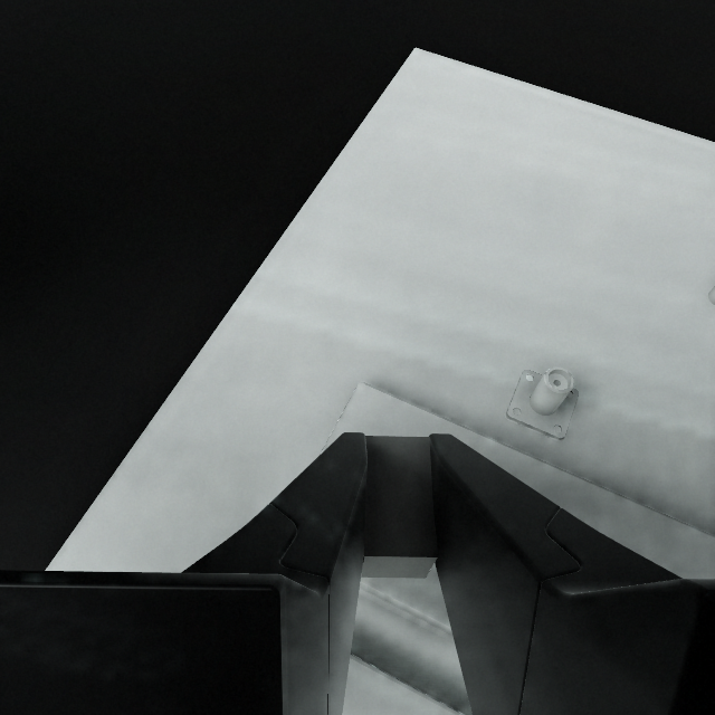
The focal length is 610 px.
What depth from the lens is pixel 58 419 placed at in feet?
0.600

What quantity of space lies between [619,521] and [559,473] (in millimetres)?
19

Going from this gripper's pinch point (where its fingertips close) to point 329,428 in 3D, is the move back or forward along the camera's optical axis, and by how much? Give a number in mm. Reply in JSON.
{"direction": "forward", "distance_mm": 63}

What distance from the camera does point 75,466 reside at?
6.92 inches

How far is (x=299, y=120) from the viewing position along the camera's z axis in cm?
25.0

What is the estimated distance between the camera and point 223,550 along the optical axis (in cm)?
6.5

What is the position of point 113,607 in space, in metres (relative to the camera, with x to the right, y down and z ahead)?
(-0.015, 0.015, 0.038)

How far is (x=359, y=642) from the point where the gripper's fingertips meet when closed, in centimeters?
6.2

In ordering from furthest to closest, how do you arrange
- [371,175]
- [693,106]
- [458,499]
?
[693,106], [371,175], [458,499]

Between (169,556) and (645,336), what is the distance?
156 mm

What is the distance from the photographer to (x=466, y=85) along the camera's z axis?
0.828ft

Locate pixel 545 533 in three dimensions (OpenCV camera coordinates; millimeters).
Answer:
(22, 21, 71)

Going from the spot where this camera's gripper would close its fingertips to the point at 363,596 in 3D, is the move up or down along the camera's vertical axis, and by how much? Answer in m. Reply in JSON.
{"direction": "down", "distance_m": 0.041}

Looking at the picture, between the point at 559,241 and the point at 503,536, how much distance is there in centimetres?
16.3

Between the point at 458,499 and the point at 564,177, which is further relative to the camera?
the point at 564,177

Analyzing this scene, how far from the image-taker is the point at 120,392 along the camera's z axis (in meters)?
0.188

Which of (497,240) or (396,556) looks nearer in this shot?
(396,556)

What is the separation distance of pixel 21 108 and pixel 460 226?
0.185m

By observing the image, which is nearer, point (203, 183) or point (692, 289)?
point (692, 289)

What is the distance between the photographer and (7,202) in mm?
224

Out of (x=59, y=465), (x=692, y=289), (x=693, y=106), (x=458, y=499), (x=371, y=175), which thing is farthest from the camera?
(x=693, y=106)

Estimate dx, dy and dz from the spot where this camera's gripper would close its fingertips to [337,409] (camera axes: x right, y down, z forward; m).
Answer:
(-0.011, -0.004, 0.066)

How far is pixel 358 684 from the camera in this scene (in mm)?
137

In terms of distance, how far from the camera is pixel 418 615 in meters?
0.148

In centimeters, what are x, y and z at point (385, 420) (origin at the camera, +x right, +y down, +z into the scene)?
(0.8, 1.8, 16.9)

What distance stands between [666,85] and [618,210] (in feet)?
0.295

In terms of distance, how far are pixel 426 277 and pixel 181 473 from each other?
9.9 centimetres
